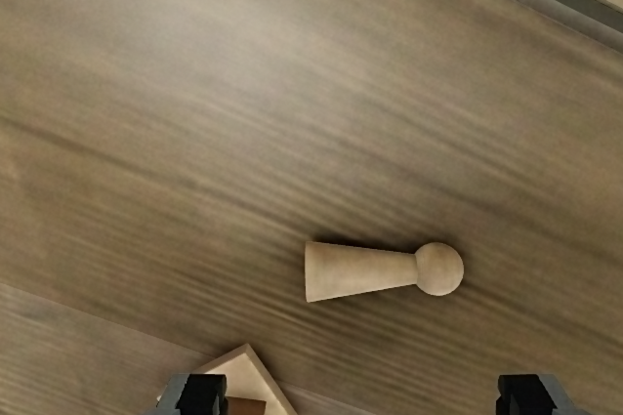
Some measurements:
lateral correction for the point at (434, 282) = right
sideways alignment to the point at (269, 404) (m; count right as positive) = -0.036
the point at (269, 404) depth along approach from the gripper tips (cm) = 6.5
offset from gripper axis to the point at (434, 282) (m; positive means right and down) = (0.029, -0.010)
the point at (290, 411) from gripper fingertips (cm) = 9.5
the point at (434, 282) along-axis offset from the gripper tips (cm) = 5.1
